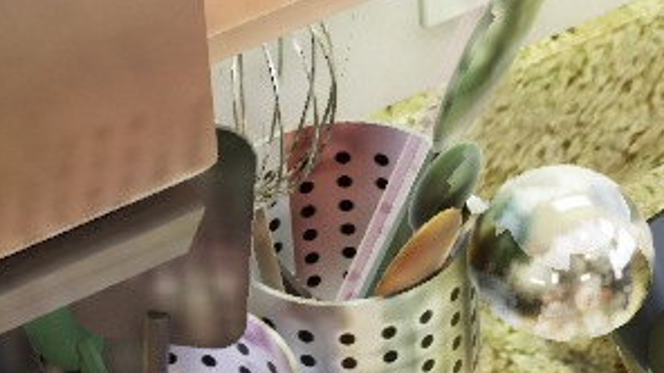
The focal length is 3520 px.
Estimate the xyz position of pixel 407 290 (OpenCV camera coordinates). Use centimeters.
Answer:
(3.0, 4.1, 140.2)

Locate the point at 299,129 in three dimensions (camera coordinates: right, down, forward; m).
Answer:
(-0.013, -0.023, 1.423)

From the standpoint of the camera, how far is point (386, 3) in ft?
5.11

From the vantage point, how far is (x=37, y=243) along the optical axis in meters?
0.95

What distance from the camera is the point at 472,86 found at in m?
1.41

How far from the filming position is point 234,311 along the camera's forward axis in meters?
1.35

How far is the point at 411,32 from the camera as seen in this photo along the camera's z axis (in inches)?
62.11

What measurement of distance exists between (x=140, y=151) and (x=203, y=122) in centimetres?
1.9

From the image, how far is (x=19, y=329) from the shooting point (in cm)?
132.6

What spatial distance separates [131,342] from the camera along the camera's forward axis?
140.0 cm

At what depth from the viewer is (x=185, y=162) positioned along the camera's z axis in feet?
3.06

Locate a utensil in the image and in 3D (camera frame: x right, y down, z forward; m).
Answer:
(465, 158), at (0.052, -0.011, 1.381)

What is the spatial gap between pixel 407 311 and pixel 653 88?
0.30m

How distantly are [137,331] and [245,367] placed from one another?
0.08 metres

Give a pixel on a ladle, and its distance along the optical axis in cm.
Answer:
(579,275), 136.1 cm
